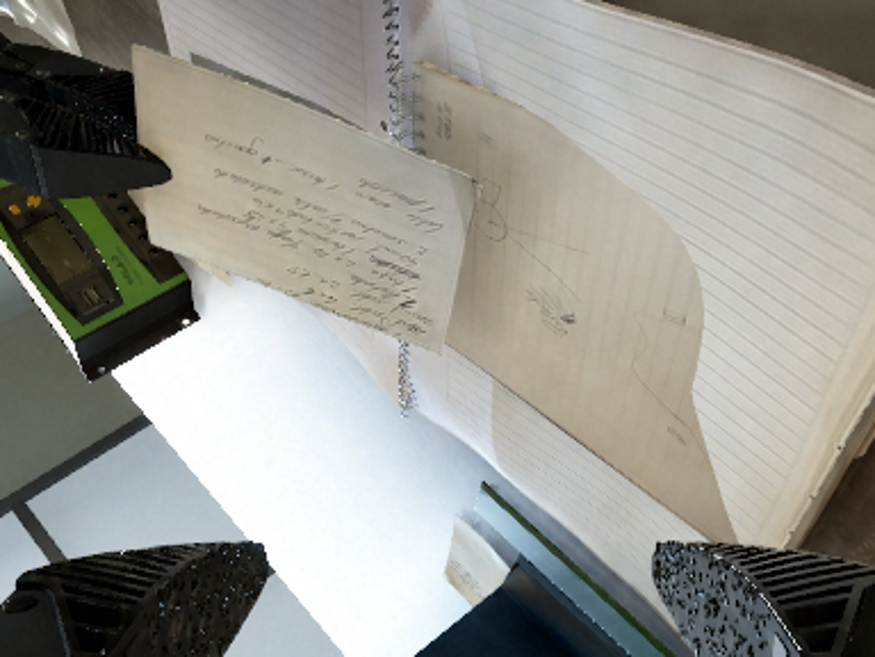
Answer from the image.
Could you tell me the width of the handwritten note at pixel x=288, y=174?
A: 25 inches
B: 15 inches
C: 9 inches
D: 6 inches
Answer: D
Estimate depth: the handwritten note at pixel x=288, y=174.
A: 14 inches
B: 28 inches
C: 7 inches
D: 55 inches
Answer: A
